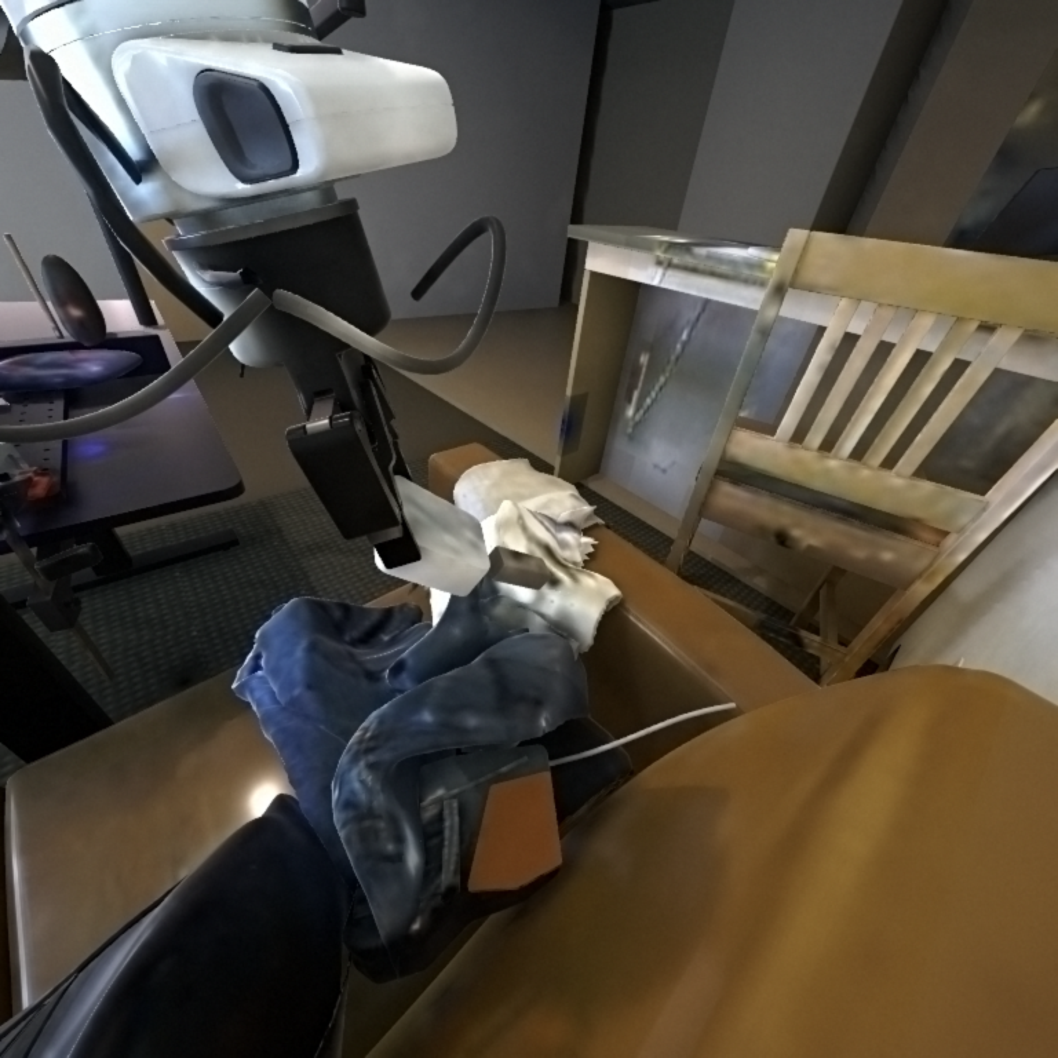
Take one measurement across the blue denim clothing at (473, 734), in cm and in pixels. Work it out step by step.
Real size ≈ 24.9 cm
Edges: (301, 809), (586, 686)
Size in the image = sqrt((586 - 301)^2 + (809 - 686)^2) = 310 px
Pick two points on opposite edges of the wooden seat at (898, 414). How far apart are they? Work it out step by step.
Real size ≈ 75.2 cm
Edges: (809, 652), (960, 249)
Size in the image = sqrt((960 - 809)^2 + (652 - 249)^2) = 430 px
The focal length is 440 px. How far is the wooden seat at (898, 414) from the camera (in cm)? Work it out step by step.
Depth = focal length * real size / size in the image = 440 * 75.2 / 430 = 76.9 cm
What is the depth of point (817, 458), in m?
0.763
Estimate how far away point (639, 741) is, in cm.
54.0
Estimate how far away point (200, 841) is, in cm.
46.1
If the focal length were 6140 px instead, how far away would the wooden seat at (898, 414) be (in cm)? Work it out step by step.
Depth = focal length * real size / size in the image = 6140 * 75.2 / 430 = 1073.8 cm
